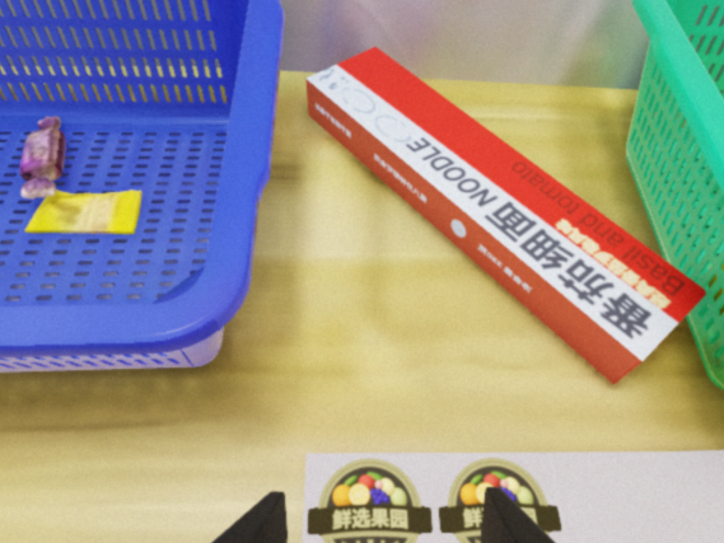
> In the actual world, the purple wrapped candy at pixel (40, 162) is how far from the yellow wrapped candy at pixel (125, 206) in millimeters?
59
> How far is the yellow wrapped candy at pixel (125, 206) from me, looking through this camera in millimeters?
310
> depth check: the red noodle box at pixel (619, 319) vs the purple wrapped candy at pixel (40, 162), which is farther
purple wrapped candy
